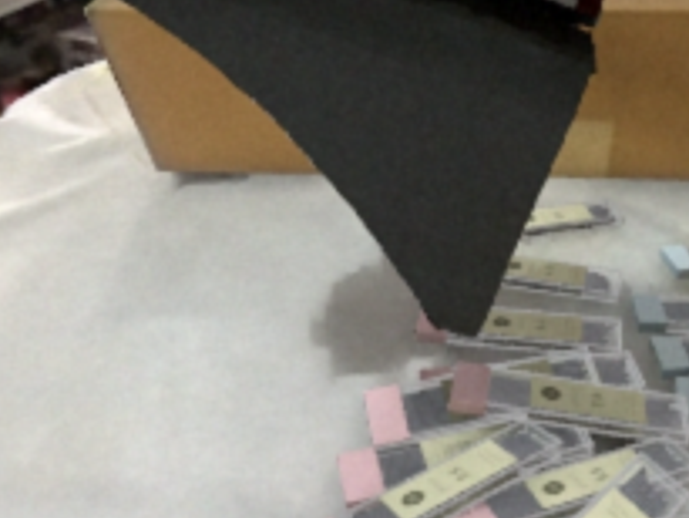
**camera to the spot at (337, 55) distance pls
a. 69.3 cm
b. 23.0 cm
c. 39.9 cm
d. 13.2 cm**
d

**camera to the spot at (270, 31) distance pls
a. 7.3 cm
b. 24.3 cm
c. 44.1 cm
d. 13.4 cm**
d

**camera to the spot at (166, 89) distance pls
a. 39.1 cm
b. 67.1 cm
c. 115.0 cm**
a

**camera to the spot at (468, 391) distance pls
a. 21.0 cm
b. 14.5 cm**
a

**camera to the spot at (646, 166) distance pls
a. 33.9 cm
b. 23.7 cm**
a

**camera to the spot at (431, 52) distance pls
a. 7.3 cm
b. 12.5 cm**
b

**I need the actual distance from the spot at (468, 391) to the spot at (337, 55), not the on-screen one.
a. 2.4 cm
b. 11.3 cm
c. 5.2 cm**
b

**Is the spot at (448, 452) more than 9.7 cm from where the picture was taken?
a. Yes
b. No**
a

